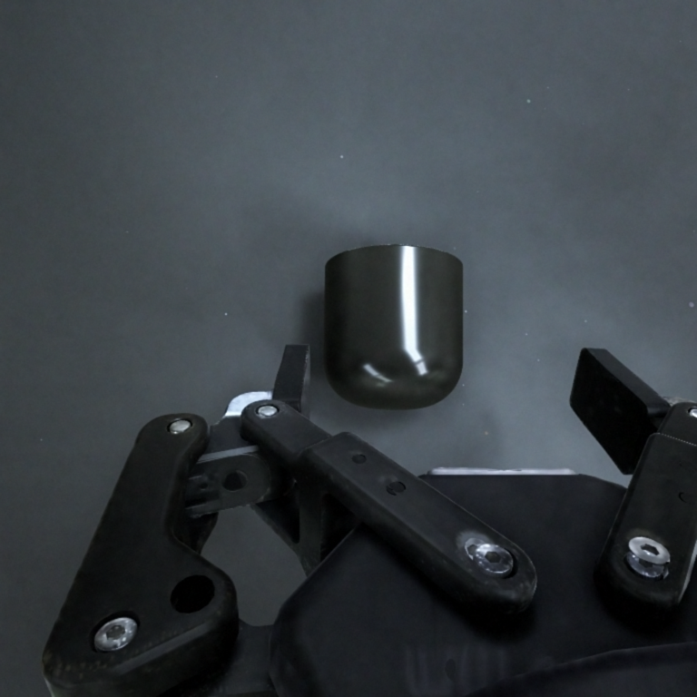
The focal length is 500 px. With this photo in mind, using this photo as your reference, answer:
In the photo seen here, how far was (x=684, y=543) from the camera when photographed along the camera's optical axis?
7.5 centimetres

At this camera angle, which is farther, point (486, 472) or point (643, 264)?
point (643, 264)

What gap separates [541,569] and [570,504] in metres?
0.018

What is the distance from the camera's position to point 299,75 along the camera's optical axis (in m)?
0.231

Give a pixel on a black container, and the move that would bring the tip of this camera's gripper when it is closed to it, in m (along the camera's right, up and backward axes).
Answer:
[377,364], offset (-0.020, -0.003, 0.012)

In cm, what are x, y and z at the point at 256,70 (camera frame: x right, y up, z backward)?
(-4.2, 12.8, -23.0)

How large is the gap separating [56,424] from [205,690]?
16.2cm

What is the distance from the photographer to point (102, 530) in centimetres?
8.1

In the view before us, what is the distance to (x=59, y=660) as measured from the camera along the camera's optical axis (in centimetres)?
6.1

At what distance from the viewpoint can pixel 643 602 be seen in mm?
68

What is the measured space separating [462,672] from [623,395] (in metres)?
0.097

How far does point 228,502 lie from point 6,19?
24.8cm

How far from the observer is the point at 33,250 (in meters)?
0.208

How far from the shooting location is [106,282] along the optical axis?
0.208 metres

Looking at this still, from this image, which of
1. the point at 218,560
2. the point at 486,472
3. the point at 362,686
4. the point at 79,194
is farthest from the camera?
the point at 79,194

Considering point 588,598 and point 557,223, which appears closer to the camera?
point 588,598

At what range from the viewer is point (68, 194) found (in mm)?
213

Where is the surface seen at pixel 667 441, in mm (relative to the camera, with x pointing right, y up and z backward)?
(62, -18, -97)
